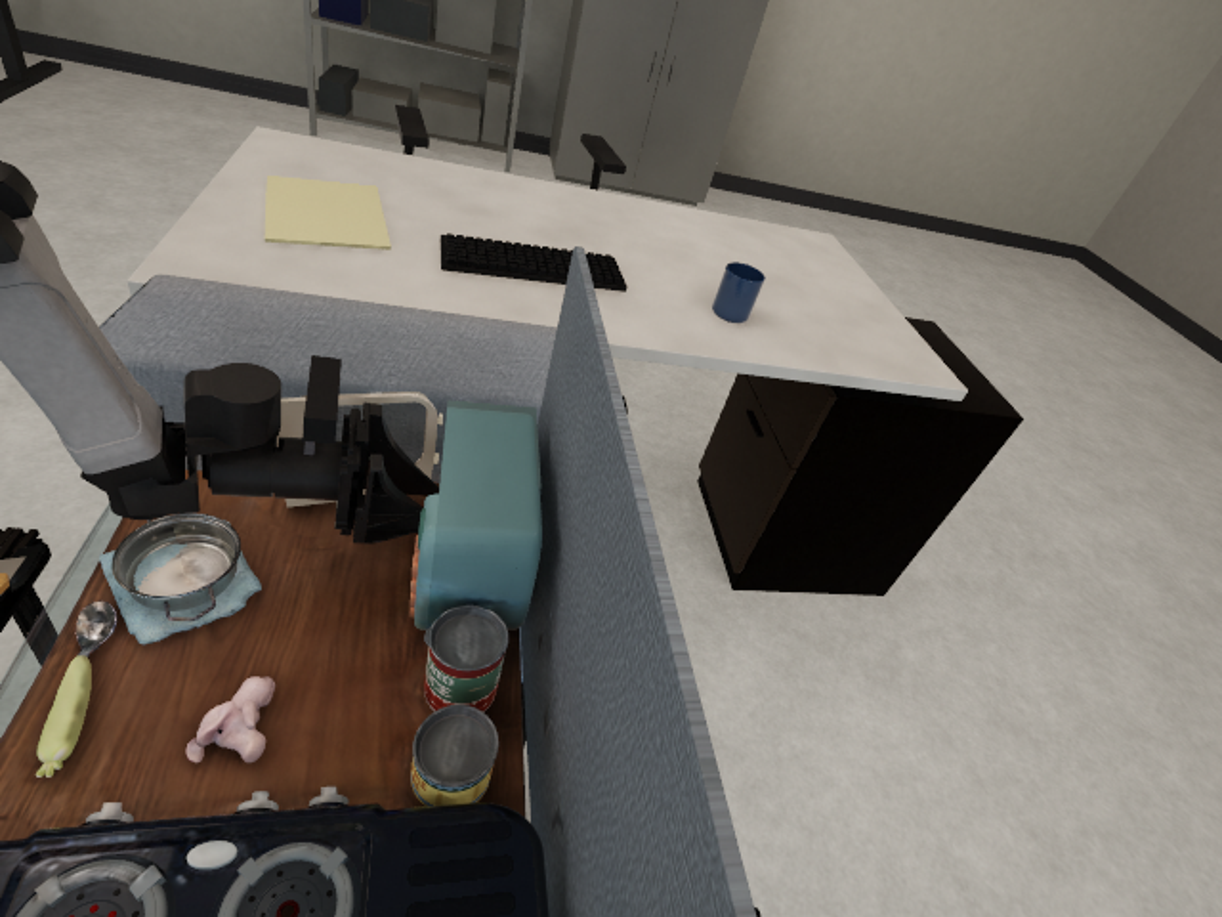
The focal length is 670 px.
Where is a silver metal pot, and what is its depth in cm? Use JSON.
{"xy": [189, 579], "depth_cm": 63.3}
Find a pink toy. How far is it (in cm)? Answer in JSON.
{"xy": [235, 730], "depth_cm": 53.0}
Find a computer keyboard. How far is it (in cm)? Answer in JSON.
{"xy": [514, 255], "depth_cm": 131.8}
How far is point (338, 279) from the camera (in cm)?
113.5
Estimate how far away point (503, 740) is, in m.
0.597
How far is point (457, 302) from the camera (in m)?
1.168
